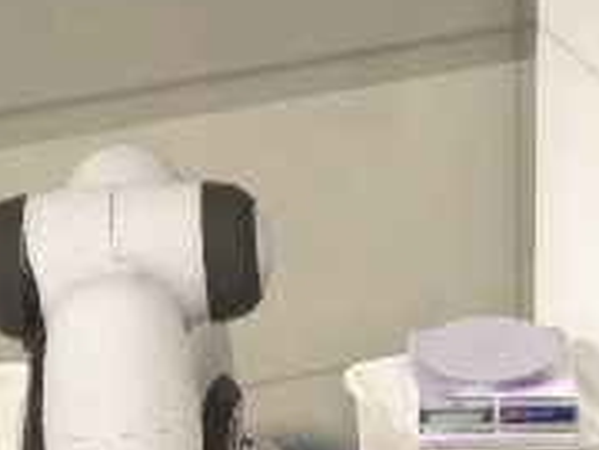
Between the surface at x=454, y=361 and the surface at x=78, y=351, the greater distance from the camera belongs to the surface at x=454, y=361.
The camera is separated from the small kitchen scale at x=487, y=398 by 3.25 meters.
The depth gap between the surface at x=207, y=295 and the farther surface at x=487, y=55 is 0.92 meters.
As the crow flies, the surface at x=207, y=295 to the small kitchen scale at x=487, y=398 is 0.82 meters.
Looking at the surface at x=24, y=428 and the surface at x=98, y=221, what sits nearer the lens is the surface at x=98, y=221.
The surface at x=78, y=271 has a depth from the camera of 2.47 meters.
